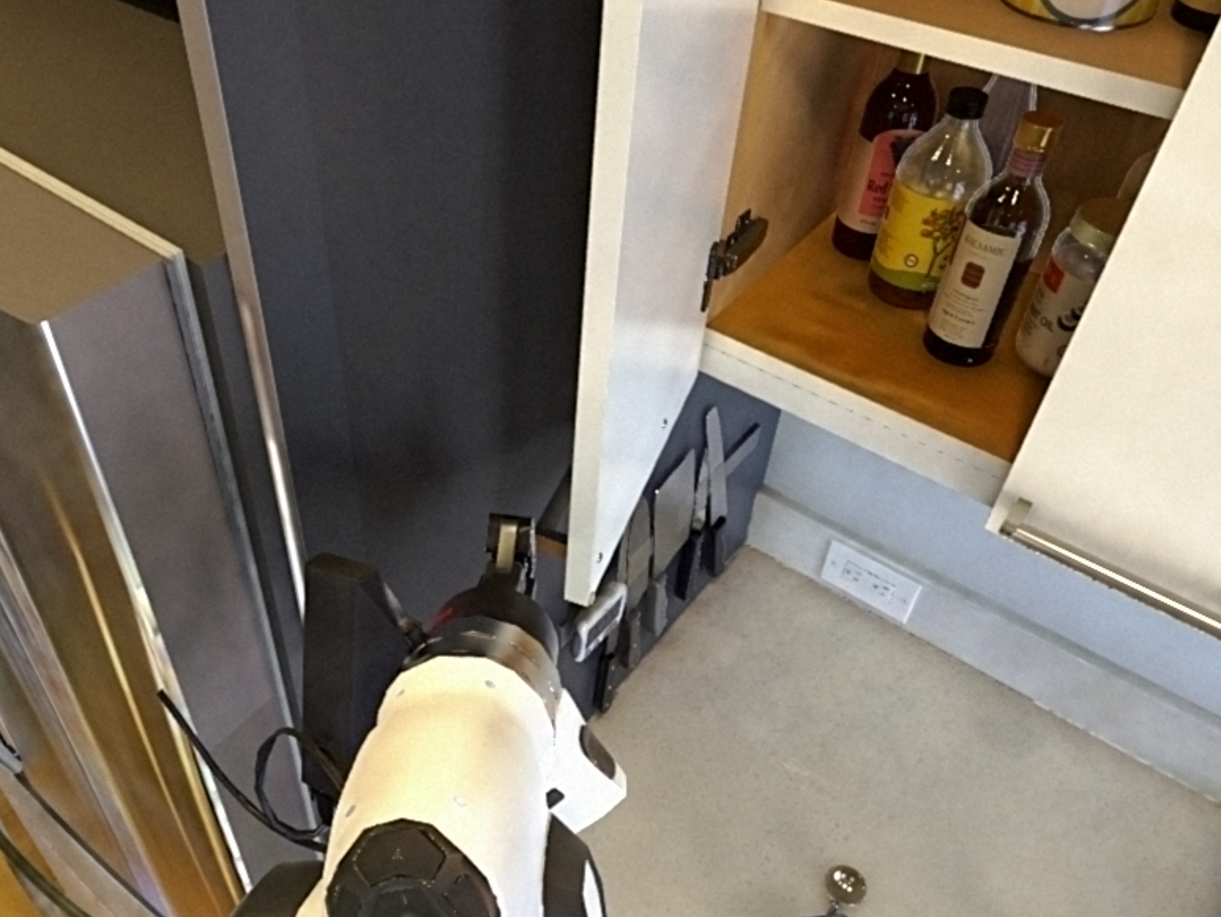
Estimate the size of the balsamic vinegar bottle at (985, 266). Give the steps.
Physical span ≈ 22.0 cm
Opposite edges: (947, 364), (1048, 112)
Span in the image = √((1048 − 947)² + (364 − 112)²) = 271 px
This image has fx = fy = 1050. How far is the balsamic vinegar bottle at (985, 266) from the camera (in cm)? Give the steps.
Depth = focal length × physical span / span in the image = 1050 × 22.0 / 271 = 85.2 cm
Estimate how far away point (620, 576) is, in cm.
111.7
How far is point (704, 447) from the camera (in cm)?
117.2
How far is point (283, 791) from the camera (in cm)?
83.8
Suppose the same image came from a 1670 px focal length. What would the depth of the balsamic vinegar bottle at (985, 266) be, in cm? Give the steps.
Depth = focal length × physical span / span in the image = 1670 × 22.0 / 271 = 135.6 cm
